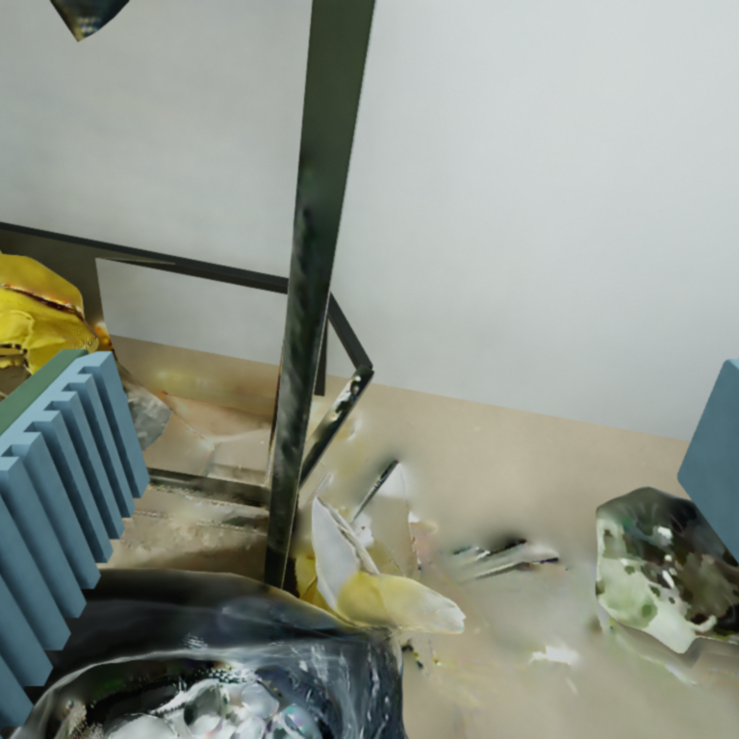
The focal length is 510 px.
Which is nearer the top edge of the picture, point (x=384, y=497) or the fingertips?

The fingertips.

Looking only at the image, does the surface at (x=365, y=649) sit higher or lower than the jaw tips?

Lower.

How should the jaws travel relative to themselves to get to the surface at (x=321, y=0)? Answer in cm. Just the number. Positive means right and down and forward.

[-2.6, -6.7, +20.0]

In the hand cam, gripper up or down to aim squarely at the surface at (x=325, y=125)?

up

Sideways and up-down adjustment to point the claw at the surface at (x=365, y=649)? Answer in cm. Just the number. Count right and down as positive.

[-0.9, +39.3]

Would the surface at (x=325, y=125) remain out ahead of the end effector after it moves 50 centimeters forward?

No.

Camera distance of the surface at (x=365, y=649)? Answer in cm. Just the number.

44.6

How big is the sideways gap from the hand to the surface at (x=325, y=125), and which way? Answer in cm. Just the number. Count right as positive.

-2.7

